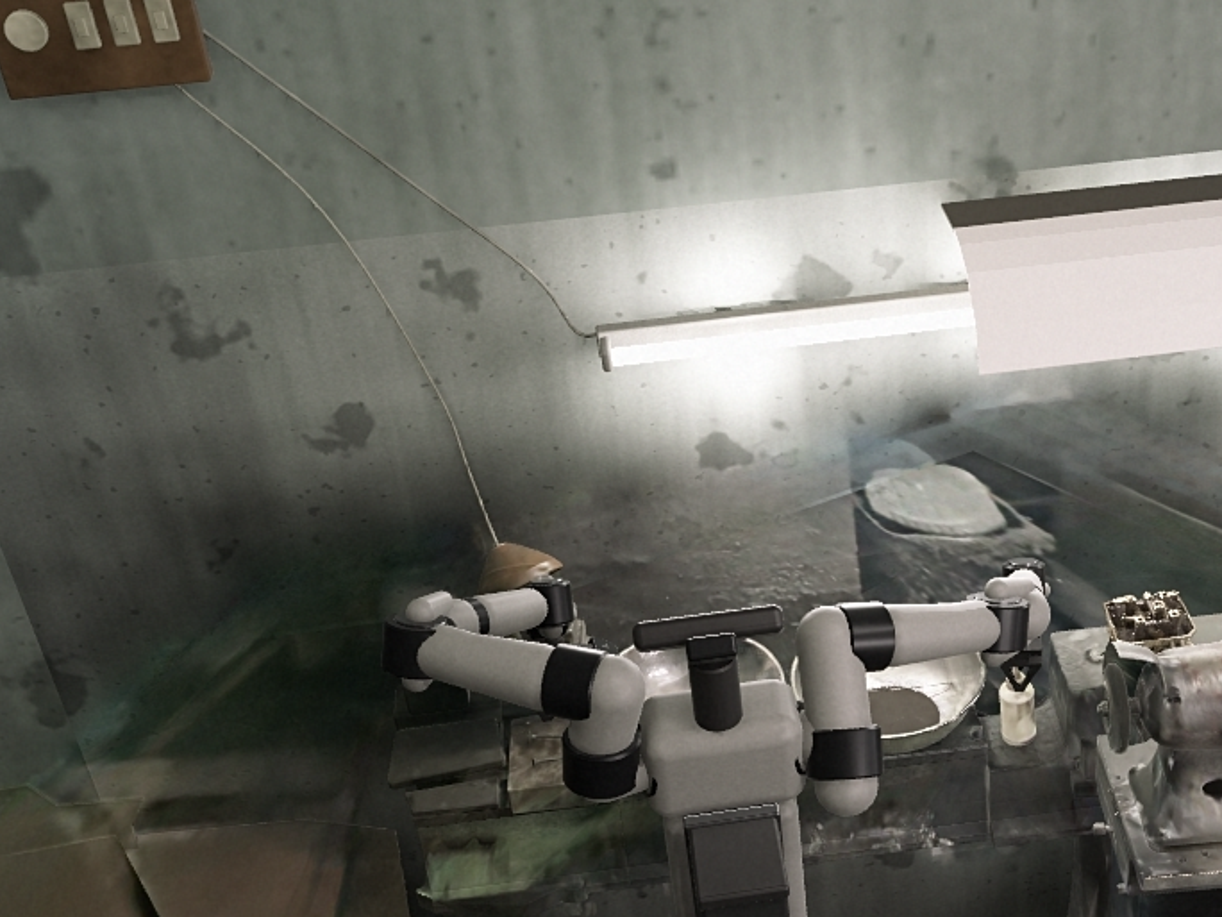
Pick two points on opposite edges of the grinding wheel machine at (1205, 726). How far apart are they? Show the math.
Actual size ≈ 30.3 cm
Endpoints: (1199, 645), (1216, 847)
Size in pixels = sqrt((1216 - 1199)^2 + (847 - 645)^2) = 203 px
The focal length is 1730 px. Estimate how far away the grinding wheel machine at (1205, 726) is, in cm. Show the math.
Distance from the camera = focal length * actual size / size in pixels = 1730 * 30.3 / 203 = 258.2 cm
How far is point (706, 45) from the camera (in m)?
2.424
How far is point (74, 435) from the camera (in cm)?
260.7
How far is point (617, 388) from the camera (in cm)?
270.7
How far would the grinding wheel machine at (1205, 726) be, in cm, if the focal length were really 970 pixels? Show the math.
Distance from the camera = focal length * actual size / size in pixels = 970 * 30.3 / 203 = 144.8 cm
